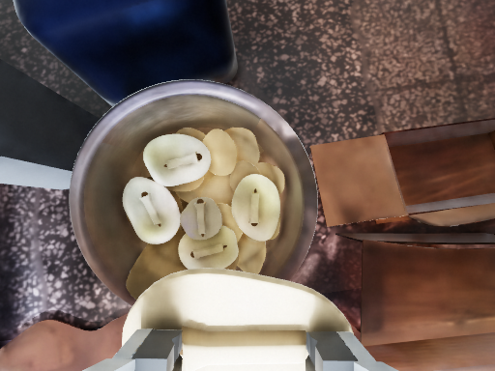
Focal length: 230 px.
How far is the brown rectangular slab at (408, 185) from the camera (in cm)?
45.2
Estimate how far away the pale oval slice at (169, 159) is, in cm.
29.8
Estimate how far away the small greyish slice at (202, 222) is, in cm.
30.1
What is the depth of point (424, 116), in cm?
57.2
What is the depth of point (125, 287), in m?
0.264
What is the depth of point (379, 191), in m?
0.422
